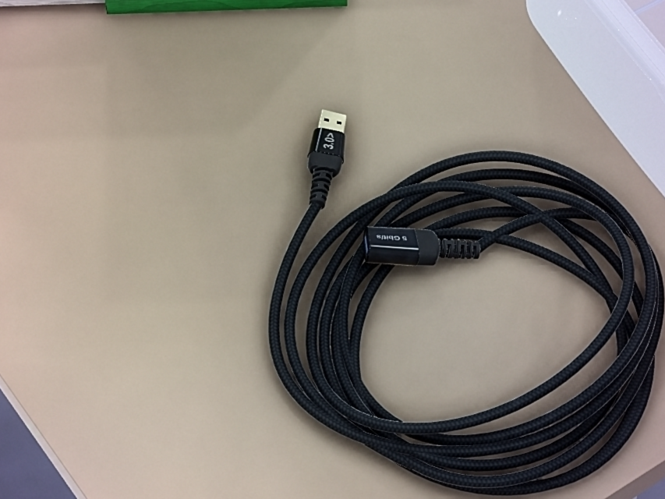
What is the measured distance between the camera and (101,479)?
96.3 centimetres

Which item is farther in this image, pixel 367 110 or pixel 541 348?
pixel 367 110

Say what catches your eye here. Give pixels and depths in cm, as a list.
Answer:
- thin black cable coil [343, 408]: 96.8 cm

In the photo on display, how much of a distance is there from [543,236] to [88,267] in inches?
7.67

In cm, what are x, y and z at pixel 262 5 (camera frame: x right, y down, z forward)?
(-3.2, -11.1, 109.0)

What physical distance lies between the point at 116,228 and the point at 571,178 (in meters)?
0.196

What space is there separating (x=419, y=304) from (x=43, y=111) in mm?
194

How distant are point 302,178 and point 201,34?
0.303 ft

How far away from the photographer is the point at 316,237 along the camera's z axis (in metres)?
1.025

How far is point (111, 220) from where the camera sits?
3.383 ft

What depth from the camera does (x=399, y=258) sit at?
1.002 metres

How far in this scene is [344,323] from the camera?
99.4 cm

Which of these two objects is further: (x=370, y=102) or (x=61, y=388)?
(x=370, y=102)

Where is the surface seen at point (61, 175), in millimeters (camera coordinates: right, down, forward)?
(-118, -32, 1044)

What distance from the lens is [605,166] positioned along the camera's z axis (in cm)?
104.2

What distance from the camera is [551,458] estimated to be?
37.98 inches

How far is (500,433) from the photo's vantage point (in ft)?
3.124
